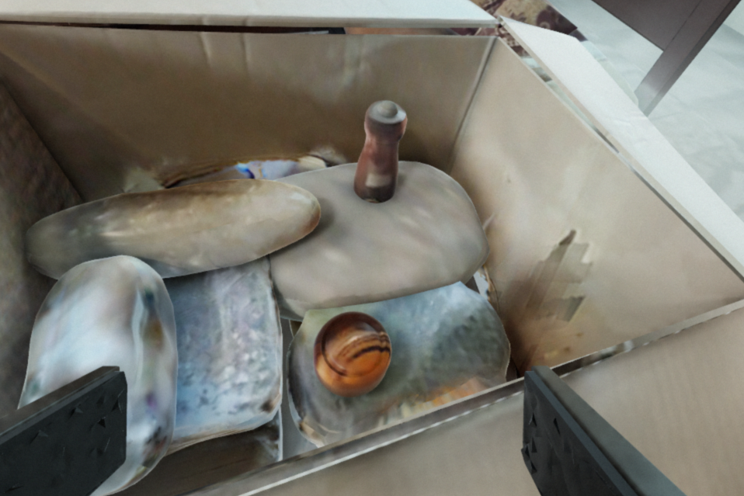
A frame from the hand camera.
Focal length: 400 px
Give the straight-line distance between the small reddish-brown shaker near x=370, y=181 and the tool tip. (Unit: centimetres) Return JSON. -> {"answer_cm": 33.3}
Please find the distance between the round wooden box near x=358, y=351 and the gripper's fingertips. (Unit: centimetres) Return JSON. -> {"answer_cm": 24.3}
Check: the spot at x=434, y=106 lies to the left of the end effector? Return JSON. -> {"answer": false}
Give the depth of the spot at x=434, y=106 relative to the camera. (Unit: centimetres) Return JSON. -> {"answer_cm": 45.8}
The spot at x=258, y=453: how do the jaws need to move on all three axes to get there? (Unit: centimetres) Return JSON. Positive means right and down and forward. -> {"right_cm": -9.7, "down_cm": 15.5, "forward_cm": 23.0}
